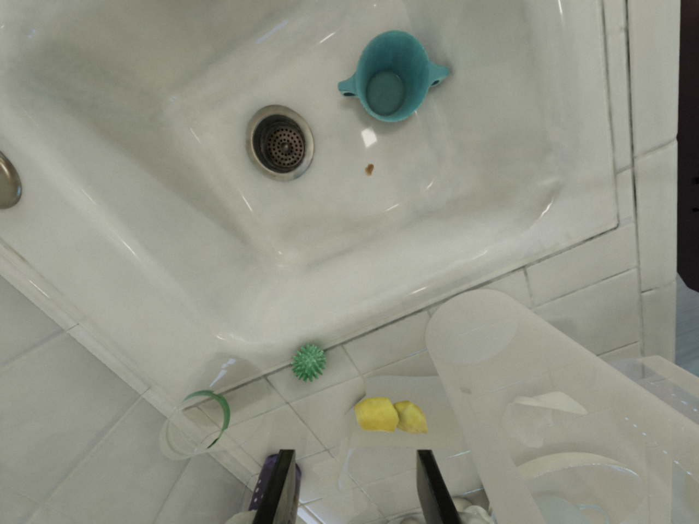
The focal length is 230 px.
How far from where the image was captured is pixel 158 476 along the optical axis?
0.275 meters

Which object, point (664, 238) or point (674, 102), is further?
point (664, 238)

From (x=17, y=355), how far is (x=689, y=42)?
79.1cm

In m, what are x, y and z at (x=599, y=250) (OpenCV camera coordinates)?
(0.264, -0.012, 0.247)

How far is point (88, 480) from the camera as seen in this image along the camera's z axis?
226 millimetres

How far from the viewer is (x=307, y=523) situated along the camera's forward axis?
433 millimetres

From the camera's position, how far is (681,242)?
36.9 centimetres

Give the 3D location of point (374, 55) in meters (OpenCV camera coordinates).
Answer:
(0.034, -0.279, 0.315)

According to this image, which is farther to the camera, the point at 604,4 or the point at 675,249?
the point at 675,249

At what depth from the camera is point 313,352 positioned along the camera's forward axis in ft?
0.860

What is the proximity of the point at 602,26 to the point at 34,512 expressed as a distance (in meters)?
0.599

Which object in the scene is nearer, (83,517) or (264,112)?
(83,517)

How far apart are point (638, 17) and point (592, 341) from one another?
1.042ft

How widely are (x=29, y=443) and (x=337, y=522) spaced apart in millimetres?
474

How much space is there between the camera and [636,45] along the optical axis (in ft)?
0.601

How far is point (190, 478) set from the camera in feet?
0.997

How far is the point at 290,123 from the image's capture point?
0.403 metres
